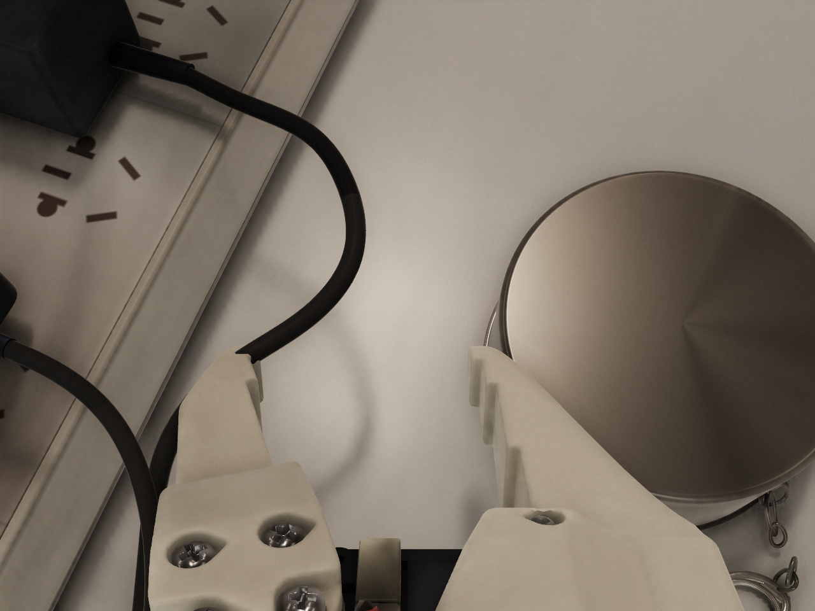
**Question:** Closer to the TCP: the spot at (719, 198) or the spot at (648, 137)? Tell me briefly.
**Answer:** That would be the spot at (719, 198).

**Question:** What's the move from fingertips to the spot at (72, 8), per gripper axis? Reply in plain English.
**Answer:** To get to the spot at (72, 8): 6.2 centimeters left, 5.9 centimeters up and 3.5 centimeters forward.

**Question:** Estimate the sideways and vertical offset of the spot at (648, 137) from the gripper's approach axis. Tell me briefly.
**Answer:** Go 7.1 centimeters right and 1.4 centimeters up.

